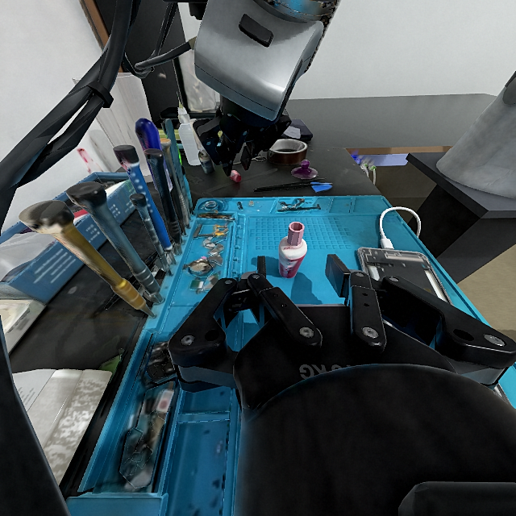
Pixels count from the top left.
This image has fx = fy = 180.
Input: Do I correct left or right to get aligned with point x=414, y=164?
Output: Right, I think.
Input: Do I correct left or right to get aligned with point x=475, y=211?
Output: Right, I think.
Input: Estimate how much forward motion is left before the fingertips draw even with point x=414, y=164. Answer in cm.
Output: Point x=414, y=164 is 24.9 cm ahead.
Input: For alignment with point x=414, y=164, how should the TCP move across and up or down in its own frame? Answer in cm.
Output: Go 26.5 cm right and 9.5 cm up.
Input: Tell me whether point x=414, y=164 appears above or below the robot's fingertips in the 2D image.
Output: Point x=414, y=164 appears above the robot's fingertips in the 2D image.
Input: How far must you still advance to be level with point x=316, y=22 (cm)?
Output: 2.2 cm along the approach axis.
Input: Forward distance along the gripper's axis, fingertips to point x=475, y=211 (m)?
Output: 0.110 m ahead.
